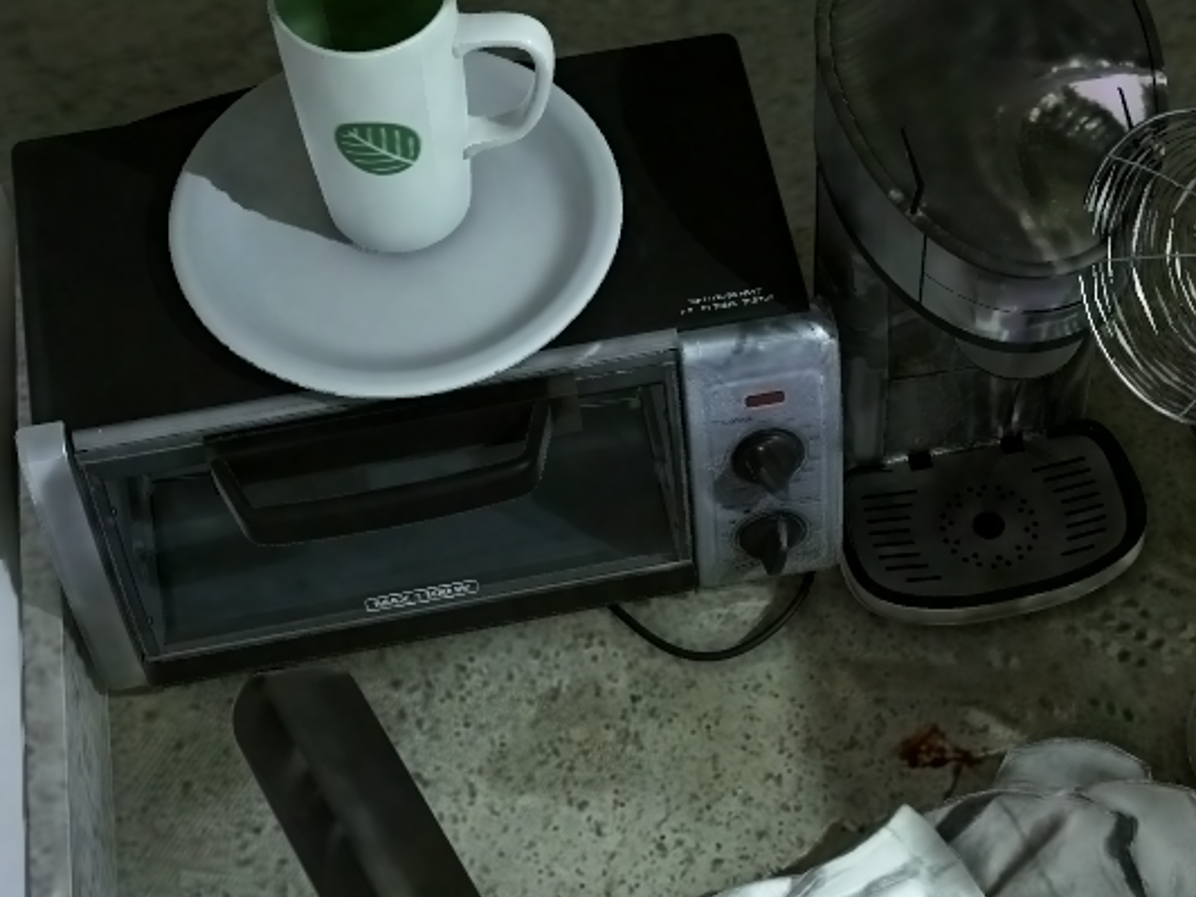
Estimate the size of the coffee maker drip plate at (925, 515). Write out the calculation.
Real span ≈ 15.4 cm
Edges: (850, 539), (1119, 491)
Apparent span = √((1119 - 850)² + (539 - 491)²) = 273 px
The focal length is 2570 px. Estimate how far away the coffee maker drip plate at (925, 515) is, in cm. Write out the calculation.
Distance = focal length · real span / apparent span = 2570 · 15.4 / 273 = 145.0 cm
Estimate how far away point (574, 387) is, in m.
1.237
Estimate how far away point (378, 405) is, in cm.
122.8
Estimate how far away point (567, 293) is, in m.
1.235
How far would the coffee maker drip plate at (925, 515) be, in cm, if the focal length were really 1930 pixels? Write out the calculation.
Distance = focal length · real span / apparent span = 1930 · 15.4 / 273 = 108.9 cm
